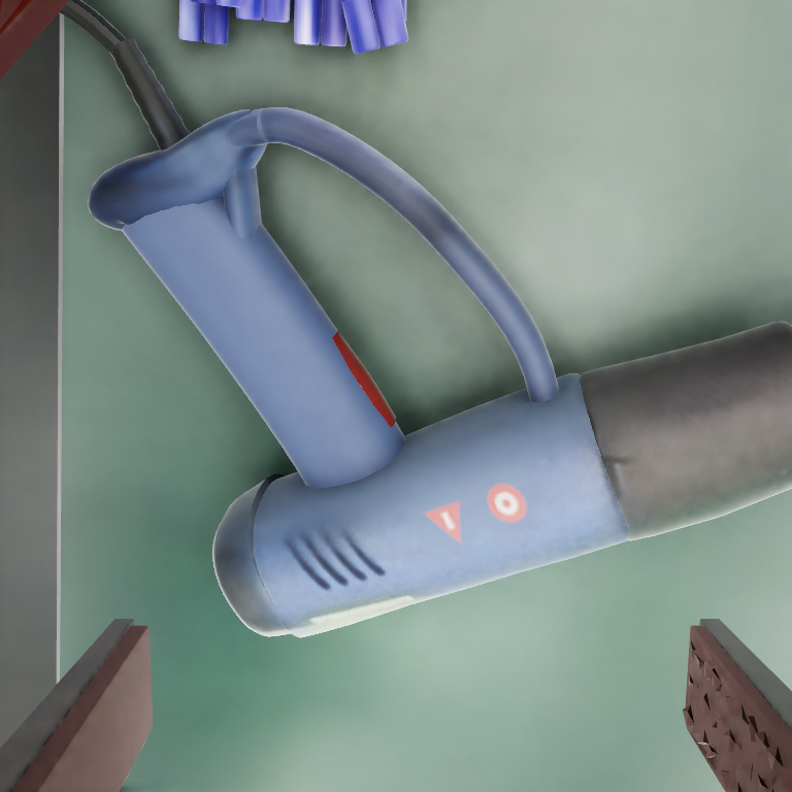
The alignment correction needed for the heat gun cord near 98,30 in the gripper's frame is 10.2 cm left and 14.7 cm up.
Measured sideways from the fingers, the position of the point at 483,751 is 3.7 cm right.
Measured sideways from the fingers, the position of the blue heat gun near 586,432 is 5.8 cm right.
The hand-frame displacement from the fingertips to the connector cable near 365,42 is 1.3 cm left, 14.1 cm up and 15.9 cm forward.
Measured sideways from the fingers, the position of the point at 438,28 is 1.1 cm right.
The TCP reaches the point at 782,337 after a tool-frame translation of 12.0 cm right, 4.8 cm up and 14.3 cm forward.
